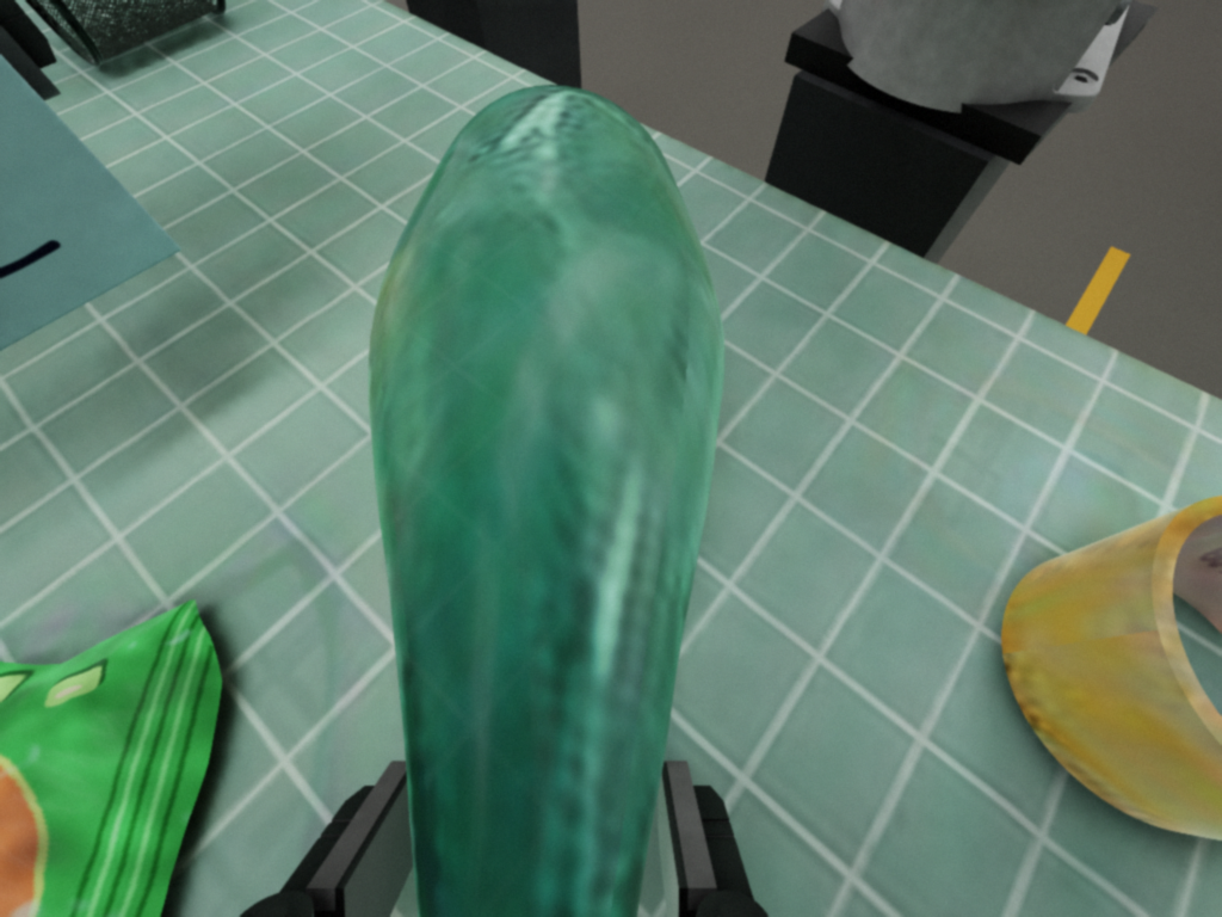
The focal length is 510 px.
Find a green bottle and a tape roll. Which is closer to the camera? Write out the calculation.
Green bottle: at (565, 209), depth ≈ 10.6 cm
Tape roll: at (1128, 706), depth ≈ 13.6 cm
Compare the depths: 10.6 < 13.6
Closer: green bottle
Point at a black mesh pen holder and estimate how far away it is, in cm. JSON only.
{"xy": [185, 12], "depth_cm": 35.6}
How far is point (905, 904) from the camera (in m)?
0.149
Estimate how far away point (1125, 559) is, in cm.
14.6
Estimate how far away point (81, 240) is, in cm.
15.3
